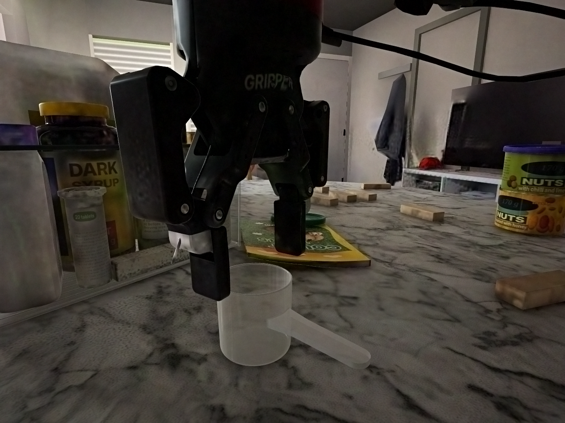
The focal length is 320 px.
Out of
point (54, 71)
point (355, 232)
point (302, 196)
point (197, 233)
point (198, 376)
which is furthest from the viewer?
point (355, 232)

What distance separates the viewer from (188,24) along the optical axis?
0.138 metres

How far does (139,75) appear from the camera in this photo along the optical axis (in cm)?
11.2

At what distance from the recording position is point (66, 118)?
11.24 inches

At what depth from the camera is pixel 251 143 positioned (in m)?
0.150

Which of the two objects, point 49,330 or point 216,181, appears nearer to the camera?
point 216,181

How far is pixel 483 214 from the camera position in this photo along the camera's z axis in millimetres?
577

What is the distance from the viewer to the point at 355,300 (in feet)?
0.867

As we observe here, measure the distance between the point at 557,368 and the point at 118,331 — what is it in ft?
0.912

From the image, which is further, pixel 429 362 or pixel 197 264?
pixel 429 362

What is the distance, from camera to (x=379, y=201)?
700 mm

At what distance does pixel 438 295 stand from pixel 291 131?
0.650 feet

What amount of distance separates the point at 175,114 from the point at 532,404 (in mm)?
217

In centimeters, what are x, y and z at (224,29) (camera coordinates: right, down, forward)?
(-2.4, -7.6, 13.1)

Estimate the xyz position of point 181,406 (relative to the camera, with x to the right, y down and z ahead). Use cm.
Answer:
(-5.1, 9.8, 15.8)

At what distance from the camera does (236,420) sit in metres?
0.150

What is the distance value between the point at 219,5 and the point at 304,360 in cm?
18.9
